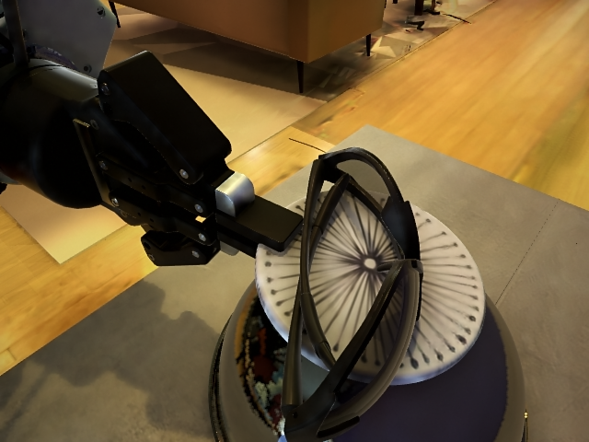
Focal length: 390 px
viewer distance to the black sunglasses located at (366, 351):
11.6 cm
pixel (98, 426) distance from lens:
23.3 cm
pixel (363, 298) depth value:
16.5 cm
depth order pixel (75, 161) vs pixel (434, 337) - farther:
pixel (75, 161)
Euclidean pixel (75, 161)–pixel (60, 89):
3.7 cm
